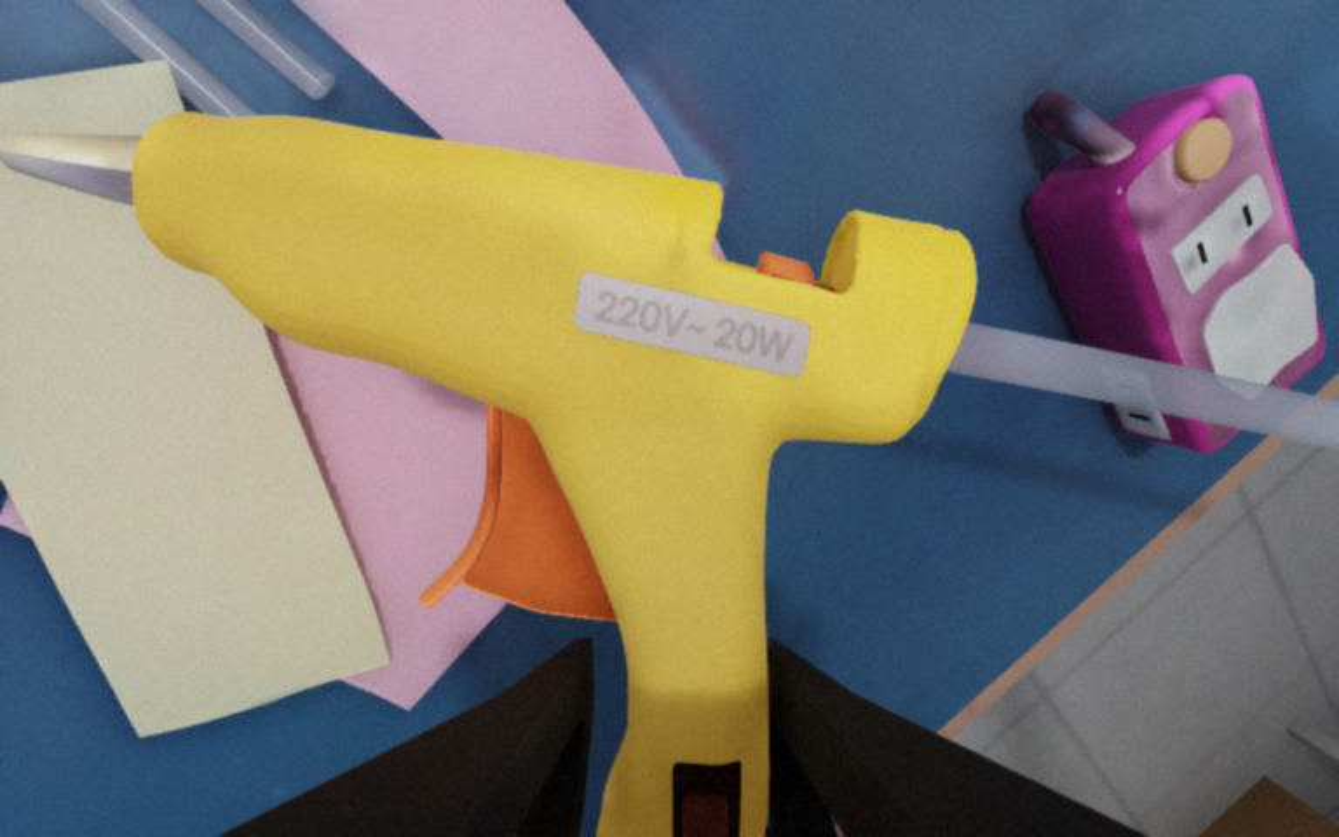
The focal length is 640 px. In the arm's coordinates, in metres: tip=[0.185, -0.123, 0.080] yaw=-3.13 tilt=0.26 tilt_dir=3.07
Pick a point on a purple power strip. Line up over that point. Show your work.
Purple power strip: at (1195, 248)
Going straight down, the gripper lands at: (609, 510)
Error right in the image ~ 0.157 m
Error up in the image ~ 0.073 m
Image right, in the arm's axes = (cos(yaw), sin(yaw)) = (cos(-3.13), sin(-3.13)) = (-1.000, -0.012)
Image up, in the arm's axes = (-sin(yaw), cos(yaw)) = (0.012, -1.000)
Move = error right * image right + error up * image up = 0.157 * (-1.000, -0.012) + 0.073 * (0.012, -1.000) = (-0.156, -0.075) m
New position = tip + move = (0.185, -0.123) + (-0.156, -0.075) = (0.029, -0.198) m
Length of the move = sqrt((-0.156)**2 + (-0.075)**2) = 0.173 m
Lined up to begin with (within 0.02 m)? 0.173 >= 0.02, so no
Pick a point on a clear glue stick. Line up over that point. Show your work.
Clear glue stick: at (241, 11)
Going straight down, the gripper lands at: (609, 510)
Error right in the image ~ -0.073 m
Error up in the image ~ 0.120 m
Image right, in the arm's axes = (cos(yaw), sin(yaw)) = (cos(-3.13), sin(-3.13)) = (-1.000, -0.012)
Image up, in the arm's axes = (-sin(yaw), cos(yaw)) = (0.012, -1.000)
Move = error right * image right + error up * image up = -0.073 * (-1.000, -0.012) + 0.120 * (0.012, -1.000) = (0.074, -0.119) m
New position = tip + move = (0.185, -0.123) + (0.074, -0.119) = (0.259, -0.242) m
Length of the move = sqrt(0.074**2 + (-0.119)**2) = 0.140 m
Lined up to begin with (within 0.02 m)? 0.140 >= 0.02, so no
